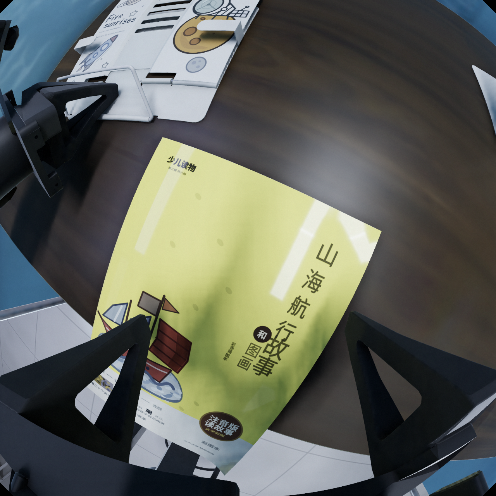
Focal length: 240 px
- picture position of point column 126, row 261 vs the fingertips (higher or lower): higher
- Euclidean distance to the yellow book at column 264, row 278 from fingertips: 4.4 cm
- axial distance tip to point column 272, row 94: 10.8 cm
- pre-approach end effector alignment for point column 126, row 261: left 8.8 cm, up 0.4 cm
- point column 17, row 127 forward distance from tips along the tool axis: 1.9 cm
